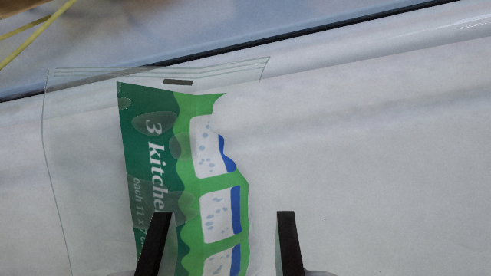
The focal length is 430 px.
**left/right distance from the fingertips to the surface at (167, 0)**
Roughly 6 cm left for the surface at (167, 0).

**The surface at (439, 169): offset from the fingertips, in the hand frame?**
It needs 9 cm right, 0 cm up and 3 cm forward.

**How far should the hand move laterally to line up with the surface at (370, 188)?**
6 cm right.

**Is it an upward or downward move in the gripper's image to point at the surface at (167, 0)?**
Camera frame says up.

**What is the projected distance from the fingertips to the surface at (167, 0) along the approach direction?**
About 25 cm.

**how far forward must the claw go to be level with the surface at (370, 188)**
That'd be 3 cm.

